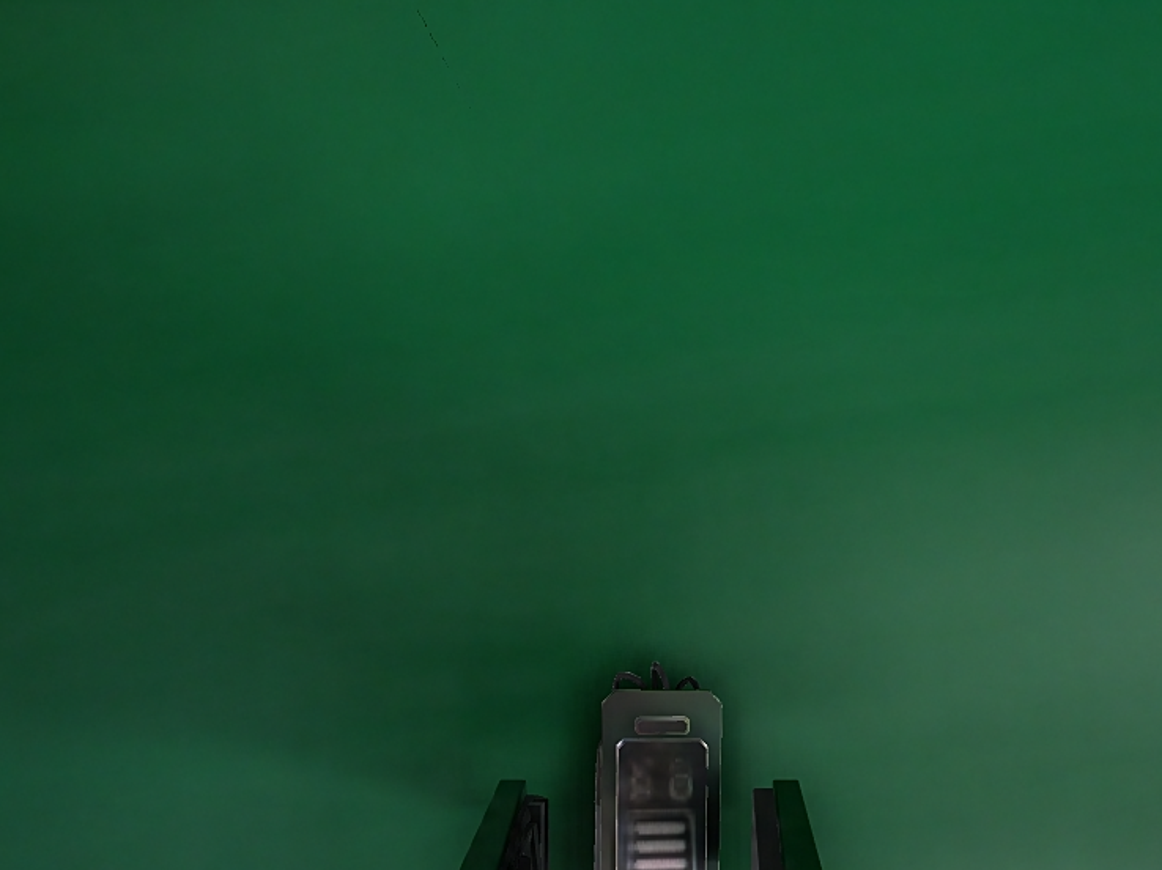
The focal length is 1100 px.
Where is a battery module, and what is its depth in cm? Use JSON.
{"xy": [679, 729], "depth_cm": 17.0}
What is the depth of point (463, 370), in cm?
18.1
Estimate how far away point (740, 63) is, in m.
0.177
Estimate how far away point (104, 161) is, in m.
0.178
